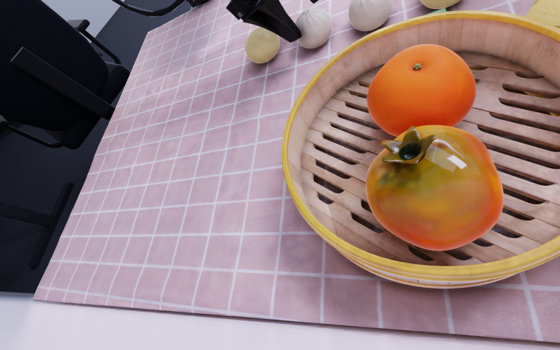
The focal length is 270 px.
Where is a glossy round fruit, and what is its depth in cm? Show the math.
Pixel: (458, 192)
Opposite edges: (407, 130), (459, 247)
Apparent size = sqrt((459 - 407)^2 + (247 - 130)^2) = 128 px
Actual size: about 7.1 cm
Distance = focal length * actual size / apparent size = 270 * 7.1 / 128 = 15.0 cm
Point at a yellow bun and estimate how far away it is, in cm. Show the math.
Pixel: (258, 50)
Opposite edges: (246, 39), (276, 53)
Apparent size = sqrt((276 - 246)^2 + (53 - 39)^2) = 33 px
Actual size: about 4.8 cm
Distance = focal length * actual size / apparent size = 270 * 4.8 / 33 = 39.3 cm
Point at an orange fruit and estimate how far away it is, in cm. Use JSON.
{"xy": [423, 95], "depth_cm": 18.6}
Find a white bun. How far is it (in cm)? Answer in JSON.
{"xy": [314, 19], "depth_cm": 34.7}
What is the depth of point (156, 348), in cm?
9.5
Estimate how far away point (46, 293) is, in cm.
40.7
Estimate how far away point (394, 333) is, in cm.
20.8
